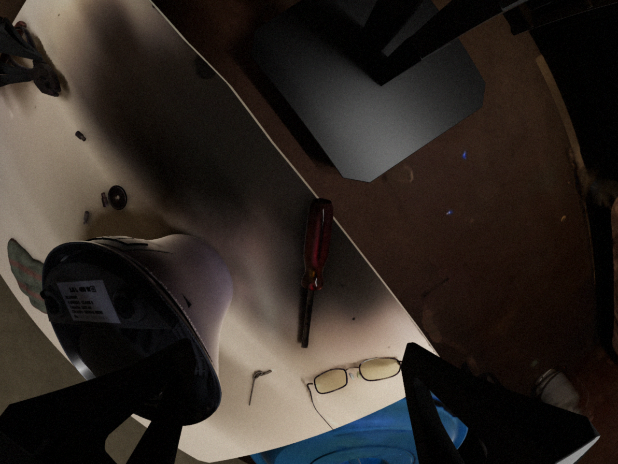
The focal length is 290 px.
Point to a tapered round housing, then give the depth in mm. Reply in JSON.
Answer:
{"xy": [186, 253], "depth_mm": 254}

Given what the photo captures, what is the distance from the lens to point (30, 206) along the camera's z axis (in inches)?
11.69

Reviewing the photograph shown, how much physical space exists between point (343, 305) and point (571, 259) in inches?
71.09

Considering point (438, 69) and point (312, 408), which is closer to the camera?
point (312, 408)

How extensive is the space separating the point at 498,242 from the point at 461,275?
0.825ft

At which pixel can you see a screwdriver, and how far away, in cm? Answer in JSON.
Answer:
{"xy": [315, 215], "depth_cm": 27.0}

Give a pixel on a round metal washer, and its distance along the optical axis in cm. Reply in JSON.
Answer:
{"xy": [115, 189], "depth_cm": 28.8}

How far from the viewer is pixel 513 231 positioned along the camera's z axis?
1175 mm

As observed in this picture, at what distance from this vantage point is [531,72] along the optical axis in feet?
2.981

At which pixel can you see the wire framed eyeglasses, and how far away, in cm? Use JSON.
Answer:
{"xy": [372, 367], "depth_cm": 35.7}

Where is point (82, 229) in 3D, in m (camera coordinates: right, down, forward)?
(-0.311, -0.004, 0.308)

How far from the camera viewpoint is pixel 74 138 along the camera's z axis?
0.266m

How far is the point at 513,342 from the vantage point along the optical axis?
1429 millimetres

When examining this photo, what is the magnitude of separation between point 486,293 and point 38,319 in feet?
5.772

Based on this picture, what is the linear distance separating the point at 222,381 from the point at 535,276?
167.0cm

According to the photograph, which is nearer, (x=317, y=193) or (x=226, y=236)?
(x=226, y=236)

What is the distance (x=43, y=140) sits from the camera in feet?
0.868

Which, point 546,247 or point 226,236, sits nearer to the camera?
point 226,236

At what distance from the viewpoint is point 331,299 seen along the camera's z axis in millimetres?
331

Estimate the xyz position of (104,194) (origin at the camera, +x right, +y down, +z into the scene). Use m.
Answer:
(-0.251, -0.046, 0.286)

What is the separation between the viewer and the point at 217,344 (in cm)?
23.1
